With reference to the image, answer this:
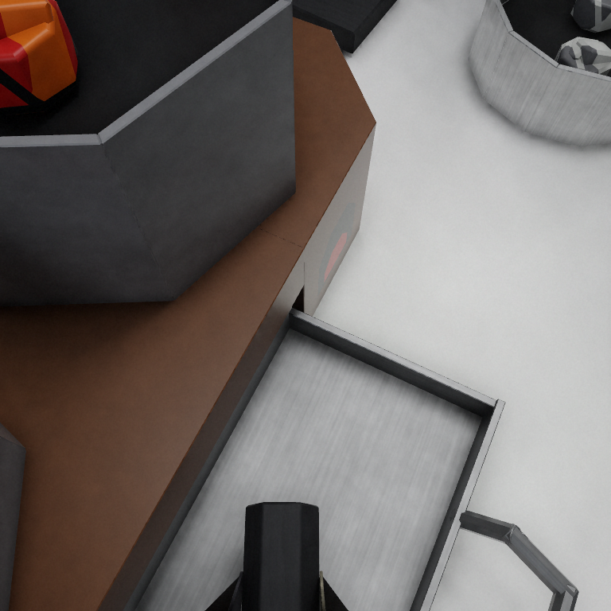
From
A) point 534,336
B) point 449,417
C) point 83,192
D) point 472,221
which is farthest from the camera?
point 472,221

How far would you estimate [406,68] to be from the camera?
323 millimetres

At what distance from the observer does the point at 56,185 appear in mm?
129

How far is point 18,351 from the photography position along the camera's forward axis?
177 millimetres

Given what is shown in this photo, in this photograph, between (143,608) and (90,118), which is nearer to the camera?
(90,118)

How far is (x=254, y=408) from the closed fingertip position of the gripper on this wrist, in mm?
69

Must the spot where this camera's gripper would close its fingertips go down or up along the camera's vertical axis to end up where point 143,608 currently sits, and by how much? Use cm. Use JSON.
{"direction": "down", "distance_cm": 2.2}

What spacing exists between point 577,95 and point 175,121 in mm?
217

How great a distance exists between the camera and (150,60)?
144 mm

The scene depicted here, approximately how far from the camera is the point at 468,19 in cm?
33.8

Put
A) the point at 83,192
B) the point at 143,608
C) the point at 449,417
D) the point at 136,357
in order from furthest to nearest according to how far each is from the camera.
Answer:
the point at 449,417, the point at 143,608, the point at 136,357, the point at 83,192

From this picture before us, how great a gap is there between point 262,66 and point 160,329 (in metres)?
0.082

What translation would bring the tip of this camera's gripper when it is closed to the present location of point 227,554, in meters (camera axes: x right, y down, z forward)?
(-0.020, 0.007, 0.033)

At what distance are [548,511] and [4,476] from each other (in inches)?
7.42

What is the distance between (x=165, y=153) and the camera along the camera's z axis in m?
0.135

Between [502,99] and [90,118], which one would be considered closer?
[90,118]

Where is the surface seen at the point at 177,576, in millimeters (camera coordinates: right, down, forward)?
(-44, 93, 207)

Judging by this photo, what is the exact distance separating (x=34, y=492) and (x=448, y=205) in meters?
0.212

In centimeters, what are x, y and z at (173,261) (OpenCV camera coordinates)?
(-3.7, -1.2, 16.8)

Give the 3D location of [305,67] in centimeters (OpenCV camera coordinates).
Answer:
(0.0, -8.9, 22.4)

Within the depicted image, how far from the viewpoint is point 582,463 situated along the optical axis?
0.236 meters

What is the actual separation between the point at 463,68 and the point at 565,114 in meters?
0.065

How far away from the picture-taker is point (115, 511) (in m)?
0.158

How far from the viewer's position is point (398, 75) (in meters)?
0.320

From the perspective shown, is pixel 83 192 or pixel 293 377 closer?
pixel 83 192

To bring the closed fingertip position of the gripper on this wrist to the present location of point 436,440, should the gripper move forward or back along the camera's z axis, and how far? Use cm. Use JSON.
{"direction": "forward", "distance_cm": 5.0}

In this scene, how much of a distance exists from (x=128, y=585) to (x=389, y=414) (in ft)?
0.360
